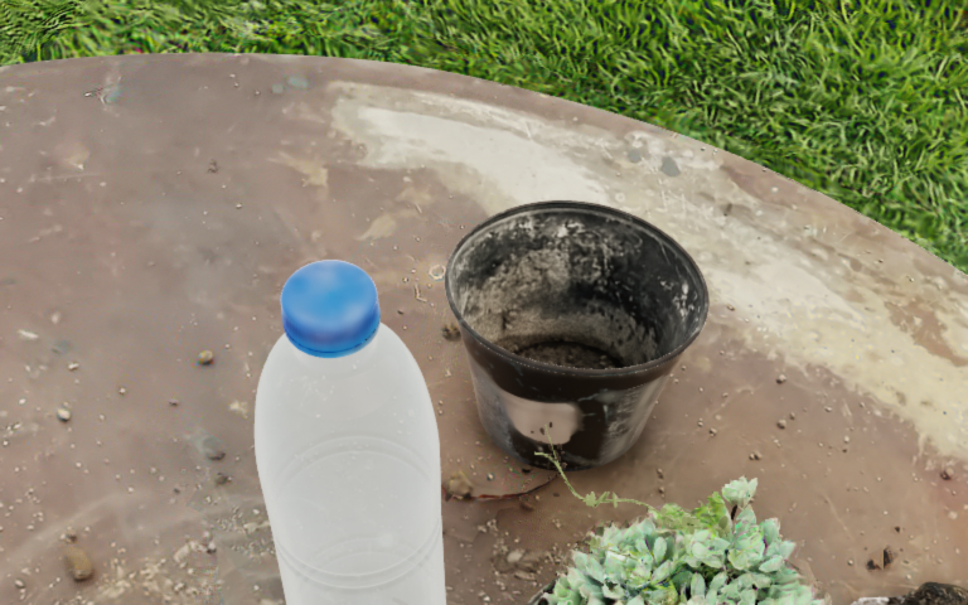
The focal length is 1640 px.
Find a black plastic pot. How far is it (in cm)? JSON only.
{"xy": [564, 319], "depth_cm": 85.7}
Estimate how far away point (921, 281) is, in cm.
92.0
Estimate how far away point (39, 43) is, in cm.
209.8
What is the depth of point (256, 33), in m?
2.100
